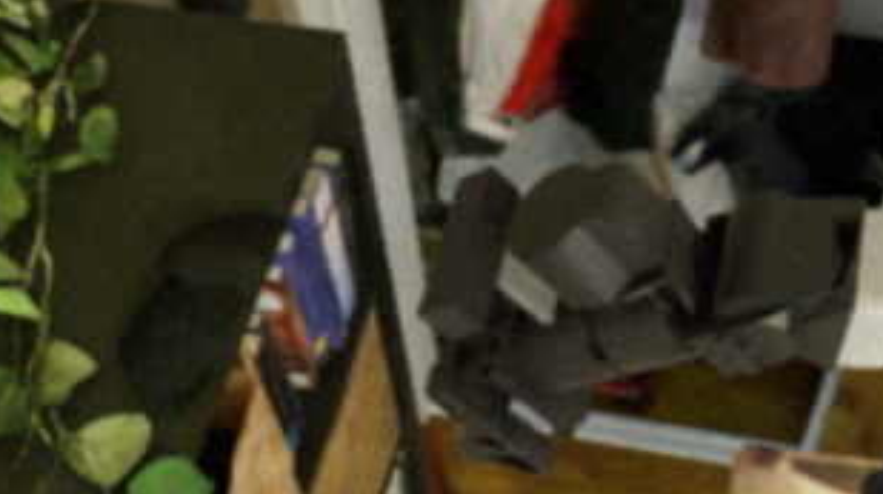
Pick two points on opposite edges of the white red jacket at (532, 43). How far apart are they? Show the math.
True size ≈ 17.4 cm
Opposite edges: (468, 38), (585, 48)
Apparent size = √((585 − 468)² + (48 − 38)²) = 117 px
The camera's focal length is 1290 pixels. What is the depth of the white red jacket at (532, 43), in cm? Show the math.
Depth = focal length × true size / apparent size = 1290 × 17.4 / 117 = 191.8 cm
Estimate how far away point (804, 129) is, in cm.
253.7
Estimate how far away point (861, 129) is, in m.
2.507
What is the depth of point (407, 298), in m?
2.422
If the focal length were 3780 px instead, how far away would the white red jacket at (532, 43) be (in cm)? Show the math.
Depth = focal length × true size / apparent size = 3780 × 17.4 / 117 = 562.2 cm
